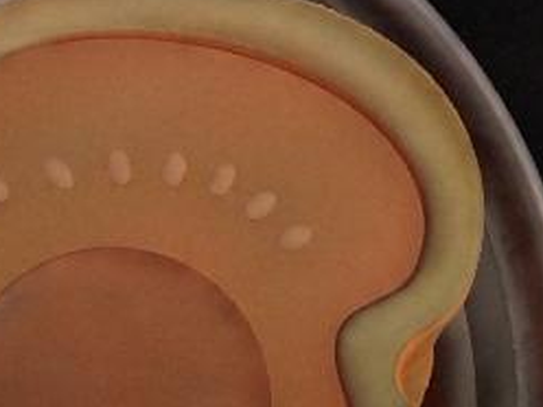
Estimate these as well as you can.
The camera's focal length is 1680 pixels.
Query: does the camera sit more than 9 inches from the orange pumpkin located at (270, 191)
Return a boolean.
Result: False
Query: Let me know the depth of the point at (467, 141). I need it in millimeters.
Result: 119
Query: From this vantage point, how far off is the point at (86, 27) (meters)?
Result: 0.118
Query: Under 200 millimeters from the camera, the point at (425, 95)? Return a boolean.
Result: True
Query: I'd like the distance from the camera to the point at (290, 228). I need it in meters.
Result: 0.117
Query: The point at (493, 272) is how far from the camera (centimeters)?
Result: 14.7
